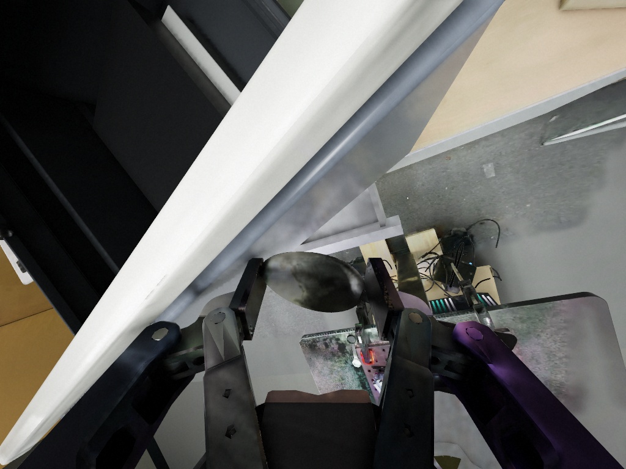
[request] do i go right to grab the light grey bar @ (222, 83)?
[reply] No
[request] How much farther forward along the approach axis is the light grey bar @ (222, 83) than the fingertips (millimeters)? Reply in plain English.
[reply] Only counting the approach direction, the light grey bar @ (222, 83) is forward of the fingertip plane by 251mm.
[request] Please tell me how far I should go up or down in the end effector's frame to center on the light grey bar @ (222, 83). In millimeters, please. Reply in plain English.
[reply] From the hand camera's perspective, the light grey bar @ (222, 83) is offset from the gripper centerline by 112mm up.
